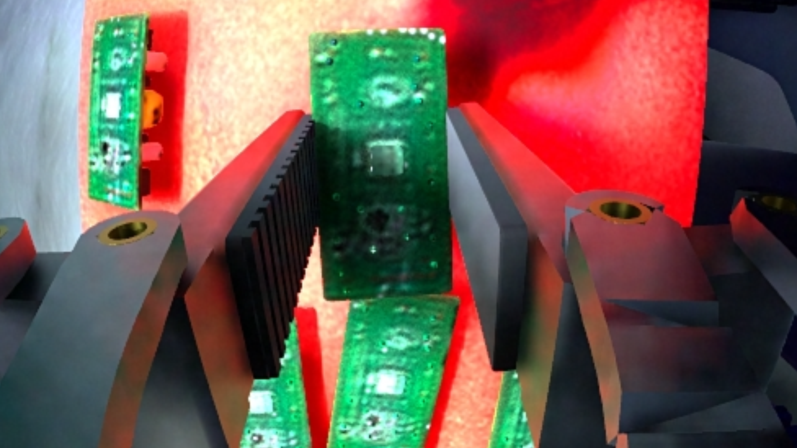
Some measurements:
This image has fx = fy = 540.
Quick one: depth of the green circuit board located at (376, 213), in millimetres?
113 millimetres
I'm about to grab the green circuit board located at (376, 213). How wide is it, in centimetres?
2.7 centimetres
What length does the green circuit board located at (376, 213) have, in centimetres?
5.7 centimetres
